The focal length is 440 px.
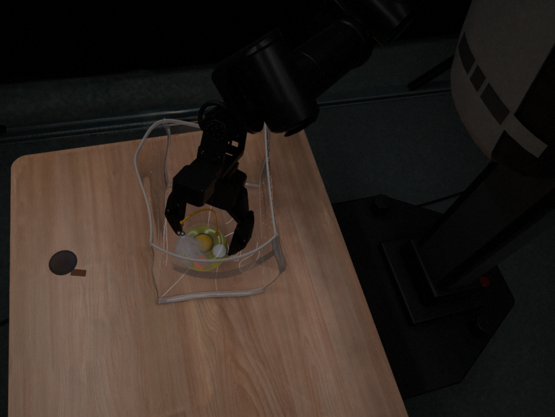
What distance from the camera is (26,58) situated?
1731mm

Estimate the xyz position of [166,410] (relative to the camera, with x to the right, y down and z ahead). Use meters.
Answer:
(-0.175, 0.316, 0.696)

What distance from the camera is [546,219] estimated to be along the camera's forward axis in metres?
0.814

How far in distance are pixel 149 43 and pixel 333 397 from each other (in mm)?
1544

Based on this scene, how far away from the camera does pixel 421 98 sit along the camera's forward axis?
6.698 ft

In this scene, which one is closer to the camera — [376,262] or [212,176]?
[212,176]

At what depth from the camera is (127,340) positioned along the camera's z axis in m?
0.740

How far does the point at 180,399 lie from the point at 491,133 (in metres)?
0.595

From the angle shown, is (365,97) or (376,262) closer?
(376,262)

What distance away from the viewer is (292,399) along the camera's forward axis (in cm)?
72.3

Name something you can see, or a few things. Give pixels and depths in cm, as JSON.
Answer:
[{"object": "yellow-green cat toy", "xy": [194, 245], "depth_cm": 65.7}]

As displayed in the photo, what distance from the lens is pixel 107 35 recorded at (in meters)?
1.702

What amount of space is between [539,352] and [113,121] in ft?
5.784

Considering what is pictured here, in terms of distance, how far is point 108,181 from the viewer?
0.881 m

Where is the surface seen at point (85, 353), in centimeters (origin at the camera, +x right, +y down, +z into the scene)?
(-31.2, 23.5, 72.4)

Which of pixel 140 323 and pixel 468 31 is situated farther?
pixel 140 323

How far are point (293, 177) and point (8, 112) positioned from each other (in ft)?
4.629

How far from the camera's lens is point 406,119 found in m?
1.966
